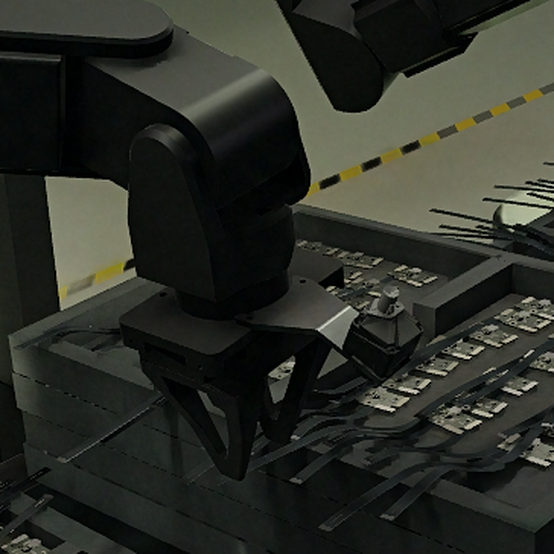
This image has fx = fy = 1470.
Comparing the circuit board at pixel (x=437, y=402) and the spot at pixel (x=171, y=396), the smaller distance from the camera belongs to the spot at pixel (x=171, y=396).
In camera coordinates, the spot at pixel (x=204, y=151) has a depth of 64cm.
How much farther the spot at pixel (x=544, y=329) is than the spot at pixel (x=52, y=125) from the camera: 33cm.
Relative to the camera, the spot at pixel (x=28, y=163) sits at a depth of 70cm.
Along the camera's viewing axis, the spot at pixel (x=19, y=192) is 132cm out.
